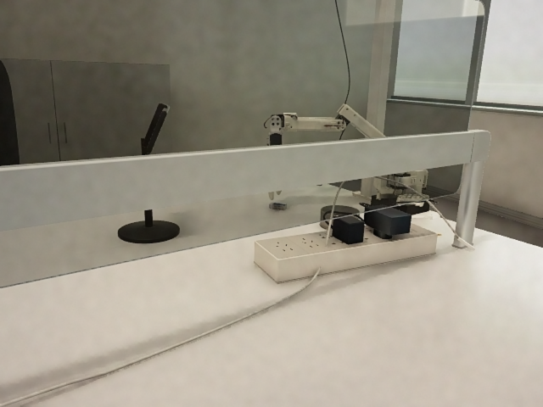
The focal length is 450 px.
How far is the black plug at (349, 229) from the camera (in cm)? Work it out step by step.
Actual span ≈ 5.3 cm
Opposite edges: (331, 232), (363, 228)
Apparent span = √((363 − 331)² + (232 − 228)²) = 32 px
Distance from the camera = focal length × actual span / apparent span = 450 × 5.3 / 32 = 74.5 cm
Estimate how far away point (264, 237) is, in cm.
82.5
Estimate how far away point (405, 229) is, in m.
0.715
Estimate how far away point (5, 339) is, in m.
0.491
